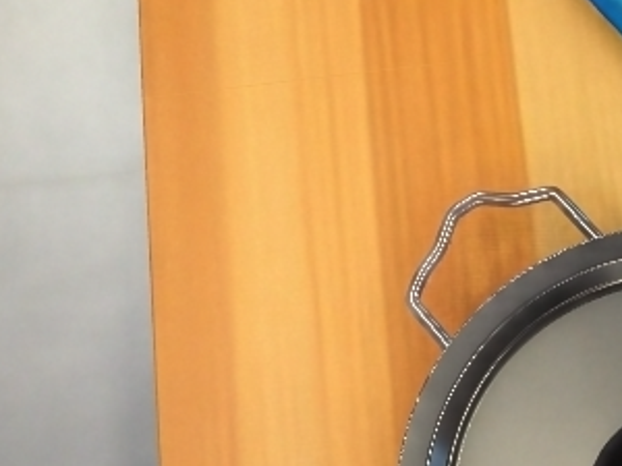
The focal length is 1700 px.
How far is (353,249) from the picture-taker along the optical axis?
339 mm

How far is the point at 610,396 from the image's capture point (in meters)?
0.29

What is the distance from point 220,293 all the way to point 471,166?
56 millimetres

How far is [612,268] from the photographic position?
0.965ft

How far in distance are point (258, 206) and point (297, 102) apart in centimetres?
2.3

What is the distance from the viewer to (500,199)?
30.9 cm

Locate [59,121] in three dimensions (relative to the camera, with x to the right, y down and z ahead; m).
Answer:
(-0.147, -0.065, 1.001)

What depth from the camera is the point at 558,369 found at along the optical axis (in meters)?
0.29

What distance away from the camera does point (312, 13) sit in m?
0.36

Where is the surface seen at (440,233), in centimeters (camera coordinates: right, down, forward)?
(2.4, 0.0, 30.9)

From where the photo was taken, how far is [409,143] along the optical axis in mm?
344

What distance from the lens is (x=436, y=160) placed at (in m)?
0.34

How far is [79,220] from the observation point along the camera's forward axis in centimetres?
97.9

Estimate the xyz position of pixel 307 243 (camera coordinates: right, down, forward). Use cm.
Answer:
(-0.1, 0.2, 34.1)
